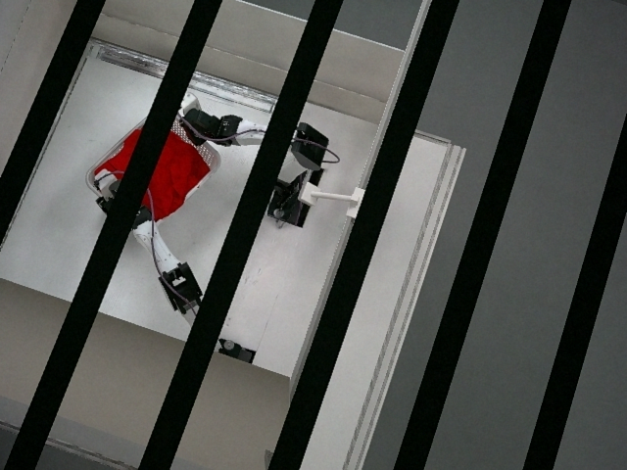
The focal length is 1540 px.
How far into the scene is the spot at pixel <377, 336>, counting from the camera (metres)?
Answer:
4.52 metres
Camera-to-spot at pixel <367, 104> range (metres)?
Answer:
4.68 metres
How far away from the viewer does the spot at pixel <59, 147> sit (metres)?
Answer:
4.71 metres
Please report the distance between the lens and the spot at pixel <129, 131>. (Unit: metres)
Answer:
4.52 metres
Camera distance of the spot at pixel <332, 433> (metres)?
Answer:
4.42 metres
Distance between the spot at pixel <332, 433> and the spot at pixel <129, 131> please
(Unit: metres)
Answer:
1.06 metres
